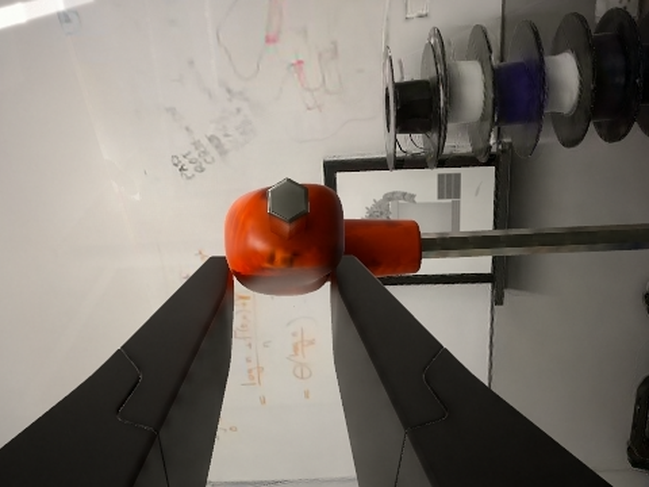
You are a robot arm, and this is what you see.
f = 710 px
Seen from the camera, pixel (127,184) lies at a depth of 1.38 metres.
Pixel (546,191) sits 1.39 metres from the camera.
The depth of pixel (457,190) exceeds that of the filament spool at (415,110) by 0.25 metres.
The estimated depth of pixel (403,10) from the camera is 1.26 metres.
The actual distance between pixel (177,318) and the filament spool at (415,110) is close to 1.04 metres.
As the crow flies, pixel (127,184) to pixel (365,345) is 1.34 metres.
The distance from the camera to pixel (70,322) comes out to 1.50 metres.
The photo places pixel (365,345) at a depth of 0.10 metres.
